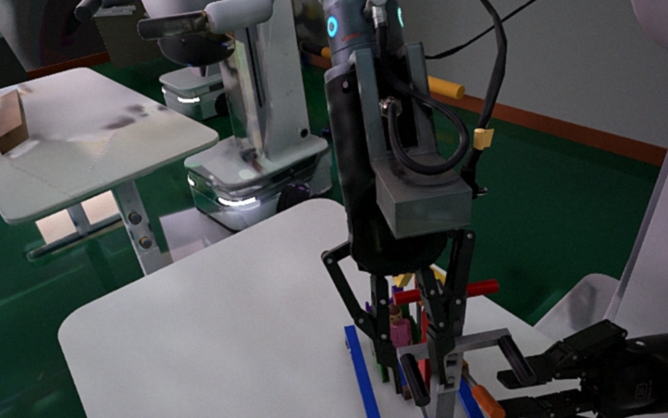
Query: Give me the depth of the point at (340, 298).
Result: about 83.1 centimetres
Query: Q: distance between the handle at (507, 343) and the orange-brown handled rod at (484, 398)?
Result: about 5.4 centimetres
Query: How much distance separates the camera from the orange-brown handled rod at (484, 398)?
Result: about 42.9 centimetres
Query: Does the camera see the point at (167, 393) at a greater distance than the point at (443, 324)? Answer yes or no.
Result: yes
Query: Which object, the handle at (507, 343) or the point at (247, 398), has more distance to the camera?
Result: the point at (247, 398)
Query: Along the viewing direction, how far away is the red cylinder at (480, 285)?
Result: about 41.8 centimetres
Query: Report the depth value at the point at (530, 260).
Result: about 198.5 centimetres
